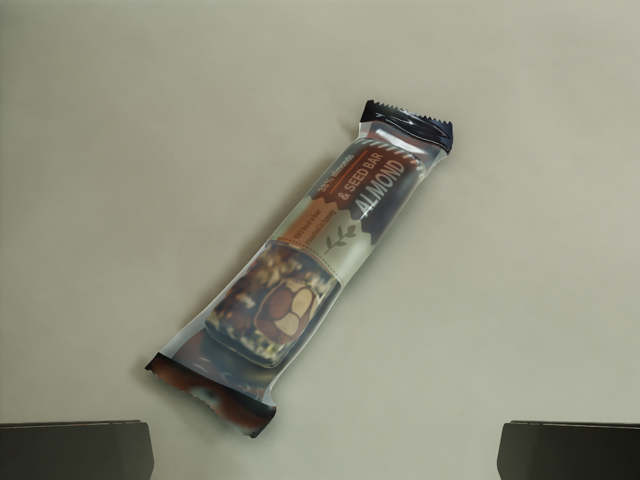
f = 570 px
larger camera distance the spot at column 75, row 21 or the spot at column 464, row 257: spot at column 75, row 21
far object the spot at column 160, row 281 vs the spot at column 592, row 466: spot at column 160, row 281
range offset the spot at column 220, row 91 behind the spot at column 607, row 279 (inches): 3
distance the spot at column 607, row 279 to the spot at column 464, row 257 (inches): 2
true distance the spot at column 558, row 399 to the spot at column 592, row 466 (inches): 5
